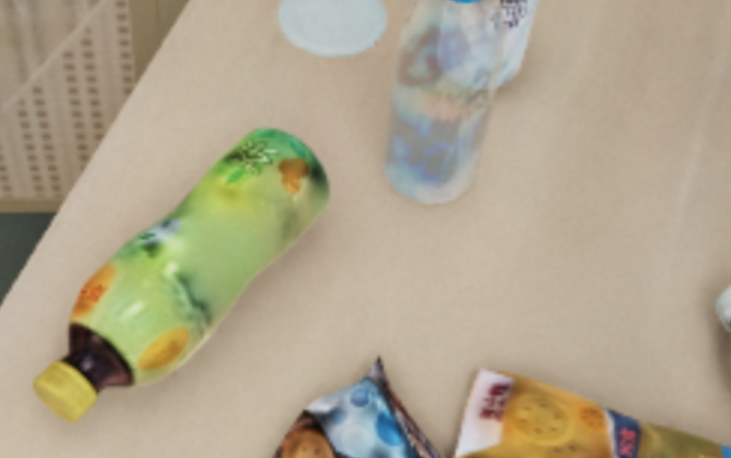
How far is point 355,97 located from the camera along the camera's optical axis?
82.2 centimetres

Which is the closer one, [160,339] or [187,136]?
[160,339]

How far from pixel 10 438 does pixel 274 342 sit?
0.156 meters

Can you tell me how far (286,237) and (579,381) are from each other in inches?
7.39

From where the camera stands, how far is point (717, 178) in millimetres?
806

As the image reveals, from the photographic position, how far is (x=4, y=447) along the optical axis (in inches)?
25.85

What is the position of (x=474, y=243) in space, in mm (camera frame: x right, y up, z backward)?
(67, -9, -761)

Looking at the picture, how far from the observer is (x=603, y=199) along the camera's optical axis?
78.9 cm

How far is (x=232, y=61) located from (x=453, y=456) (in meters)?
0.316

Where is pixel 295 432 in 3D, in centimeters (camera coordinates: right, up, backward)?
(-3.8, -10.9, -65.6)

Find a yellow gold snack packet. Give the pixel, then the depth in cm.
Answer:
[507,453], 65.3 cm

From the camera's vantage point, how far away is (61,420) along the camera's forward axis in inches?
26.33

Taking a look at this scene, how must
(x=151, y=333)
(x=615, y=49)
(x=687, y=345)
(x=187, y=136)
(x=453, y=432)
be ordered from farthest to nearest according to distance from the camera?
(x=615, y=49), (x=187, y=136), (x=687, y=345), (x=453, y=432), (x=151, y=333)

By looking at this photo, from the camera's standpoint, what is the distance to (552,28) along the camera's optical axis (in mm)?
873

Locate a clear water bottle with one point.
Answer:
(441, 112)

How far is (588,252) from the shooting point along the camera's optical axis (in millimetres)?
764

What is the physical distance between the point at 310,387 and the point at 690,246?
0.258 metres

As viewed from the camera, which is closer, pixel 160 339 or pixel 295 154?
pixel 160 339

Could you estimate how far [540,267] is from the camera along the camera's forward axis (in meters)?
0.754
